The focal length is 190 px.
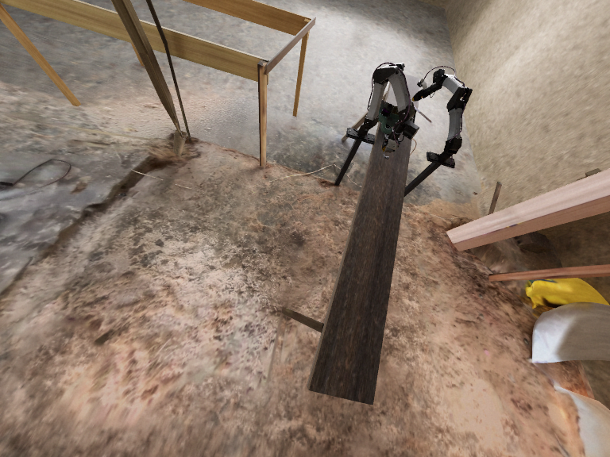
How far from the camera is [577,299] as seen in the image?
1407 millimetres

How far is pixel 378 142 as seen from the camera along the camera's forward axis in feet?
4.504

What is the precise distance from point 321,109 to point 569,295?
2843mm

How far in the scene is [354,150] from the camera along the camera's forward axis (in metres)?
1.464

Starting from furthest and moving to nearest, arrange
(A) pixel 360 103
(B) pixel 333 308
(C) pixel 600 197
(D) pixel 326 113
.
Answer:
(A) pixel 360 103 > (D) pixel 326 113 > (C) pixel 600 197 > (B) pixel 333 308

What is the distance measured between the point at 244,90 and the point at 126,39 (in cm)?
121.9

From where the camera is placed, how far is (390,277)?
978mm

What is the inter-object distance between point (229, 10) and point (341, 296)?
2486 millimetres

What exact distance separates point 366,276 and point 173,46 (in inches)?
72.39

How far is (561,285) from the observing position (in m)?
1.450

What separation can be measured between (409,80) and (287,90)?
4.740ft

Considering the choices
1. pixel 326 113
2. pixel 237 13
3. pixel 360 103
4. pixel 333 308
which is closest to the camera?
pixel 333 308

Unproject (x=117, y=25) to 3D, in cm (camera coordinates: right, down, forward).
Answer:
(-118.2, -127.7, 120.4)

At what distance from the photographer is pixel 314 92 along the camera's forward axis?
100.75 inches

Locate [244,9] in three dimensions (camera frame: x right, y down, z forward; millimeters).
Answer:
(-520, -1880, 1638)

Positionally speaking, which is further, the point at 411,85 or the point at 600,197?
the point at 411,85

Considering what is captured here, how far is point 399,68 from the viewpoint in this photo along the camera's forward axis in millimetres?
974

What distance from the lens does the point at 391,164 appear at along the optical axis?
4.276ft

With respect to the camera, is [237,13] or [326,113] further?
[326,113]

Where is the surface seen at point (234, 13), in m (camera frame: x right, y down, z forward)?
(-0.614, -1.884, 1.671)

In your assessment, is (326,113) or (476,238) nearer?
(476,238)

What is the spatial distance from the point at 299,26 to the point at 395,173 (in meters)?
1.569

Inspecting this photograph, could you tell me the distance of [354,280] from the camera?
3.083ft
